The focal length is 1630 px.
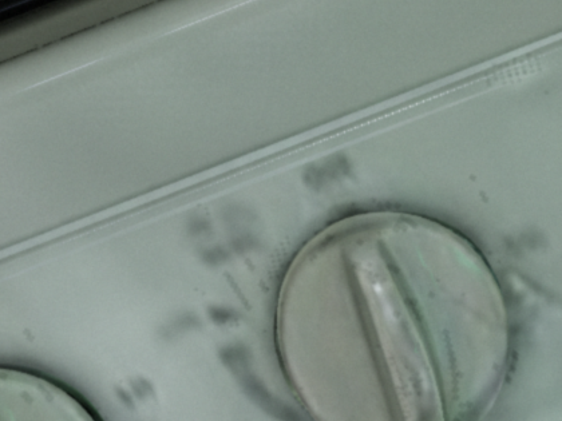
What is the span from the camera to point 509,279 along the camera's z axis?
350 mm

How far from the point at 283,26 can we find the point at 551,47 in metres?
0.055

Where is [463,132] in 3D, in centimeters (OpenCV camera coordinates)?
(3.8, -1.6, 33.7)

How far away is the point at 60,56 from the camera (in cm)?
32.2

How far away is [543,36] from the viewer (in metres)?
0.331

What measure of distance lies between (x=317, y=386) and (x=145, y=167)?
58 millimetres

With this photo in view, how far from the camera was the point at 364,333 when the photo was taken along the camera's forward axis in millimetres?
328

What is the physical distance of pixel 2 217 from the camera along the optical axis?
13.05 inches

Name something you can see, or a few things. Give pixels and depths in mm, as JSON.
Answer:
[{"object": "burner knob", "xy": [408, 350], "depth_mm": 317}]

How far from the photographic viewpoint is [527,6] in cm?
32.8

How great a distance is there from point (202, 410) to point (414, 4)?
0.325ft

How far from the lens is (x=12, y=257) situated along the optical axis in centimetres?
33.6

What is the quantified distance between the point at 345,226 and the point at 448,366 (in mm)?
38

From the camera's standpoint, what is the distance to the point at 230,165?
1.100ft

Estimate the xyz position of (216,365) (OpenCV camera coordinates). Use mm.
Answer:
(-14, 33, 350)
